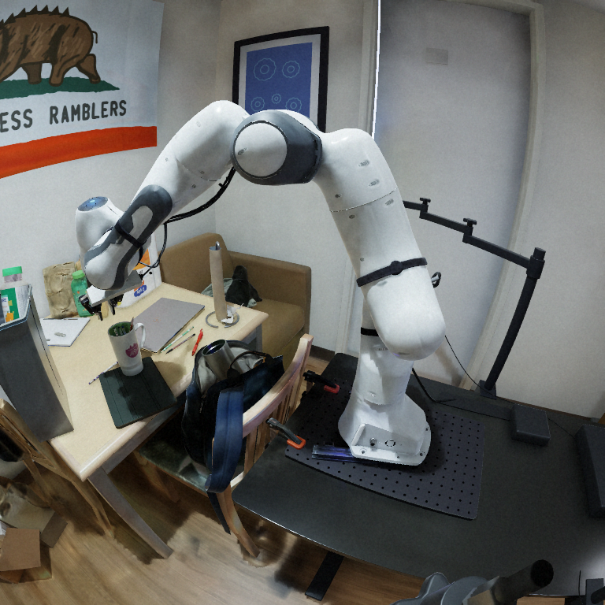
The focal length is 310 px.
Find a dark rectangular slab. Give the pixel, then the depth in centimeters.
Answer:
[148,387], 80.6 centimeters

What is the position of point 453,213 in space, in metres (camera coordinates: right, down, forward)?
(0.827, -0.490, 1.522)

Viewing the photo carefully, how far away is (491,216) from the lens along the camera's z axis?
1.428m

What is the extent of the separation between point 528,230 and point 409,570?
1572mm

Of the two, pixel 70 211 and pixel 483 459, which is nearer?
pixel 483 459

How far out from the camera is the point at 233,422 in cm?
60.8

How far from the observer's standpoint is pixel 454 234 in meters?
1.568

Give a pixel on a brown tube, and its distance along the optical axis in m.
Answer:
[215, 266], 1.050 m

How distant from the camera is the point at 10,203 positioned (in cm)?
81.7

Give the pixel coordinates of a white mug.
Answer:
[124, 352]

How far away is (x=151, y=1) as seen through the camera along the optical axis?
0.955 meters

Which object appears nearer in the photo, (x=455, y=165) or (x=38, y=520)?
(x=38, y=520)

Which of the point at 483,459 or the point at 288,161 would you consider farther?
the point at 483,459

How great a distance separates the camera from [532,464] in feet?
1.889

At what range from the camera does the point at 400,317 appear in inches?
16.37

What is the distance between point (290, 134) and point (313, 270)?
63.63 inches

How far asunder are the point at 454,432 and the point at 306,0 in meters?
2.171

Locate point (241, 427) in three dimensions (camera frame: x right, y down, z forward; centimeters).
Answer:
(-12.8, 26.1, 60.6)

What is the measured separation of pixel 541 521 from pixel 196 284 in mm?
1901

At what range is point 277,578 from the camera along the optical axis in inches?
35.26
